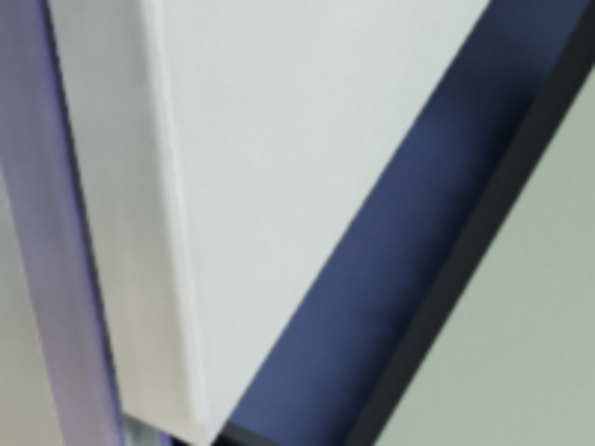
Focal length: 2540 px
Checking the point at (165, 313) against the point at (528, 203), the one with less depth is the point at (165, 313).
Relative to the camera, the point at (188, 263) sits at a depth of 37.4 cm.
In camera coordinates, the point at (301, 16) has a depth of 37.4 cm.
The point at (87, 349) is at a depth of 41.4 cm.
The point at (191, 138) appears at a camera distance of 35.2 cm.
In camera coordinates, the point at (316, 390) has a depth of 75.3 cm.
